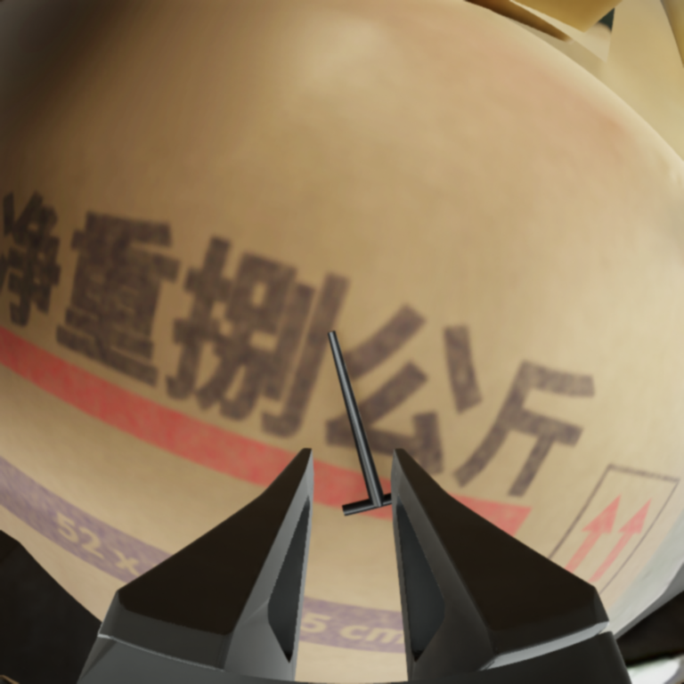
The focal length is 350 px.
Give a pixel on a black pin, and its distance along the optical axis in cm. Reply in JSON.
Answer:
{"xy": [358, 435], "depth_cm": 12.1}

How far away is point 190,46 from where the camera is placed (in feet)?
0.310

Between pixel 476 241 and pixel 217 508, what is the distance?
5.77 inches

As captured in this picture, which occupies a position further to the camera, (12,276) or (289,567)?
(12,276)

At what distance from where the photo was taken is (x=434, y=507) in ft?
0.214

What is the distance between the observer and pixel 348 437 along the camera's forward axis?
0.126 meters

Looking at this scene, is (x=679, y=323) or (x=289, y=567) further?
(x=679, y=323)

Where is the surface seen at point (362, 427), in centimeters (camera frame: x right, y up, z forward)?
(0.7, -3.0, 12.1)

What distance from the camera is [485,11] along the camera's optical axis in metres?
0.091

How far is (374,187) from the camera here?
108 millimetres

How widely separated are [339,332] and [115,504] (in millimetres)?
138

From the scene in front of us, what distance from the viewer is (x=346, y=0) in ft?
0.299

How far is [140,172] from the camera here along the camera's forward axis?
10.5cm

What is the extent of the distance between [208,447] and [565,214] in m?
0.164

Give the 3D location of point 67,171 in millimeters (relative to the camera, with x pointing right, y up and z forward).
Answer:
(-114, 71, 103)

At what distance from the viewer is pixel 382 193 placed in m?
0.109

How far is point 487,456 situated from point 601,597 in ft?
0.629

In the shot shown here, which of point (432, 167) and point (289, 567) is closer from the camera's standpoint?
point (289, 567)
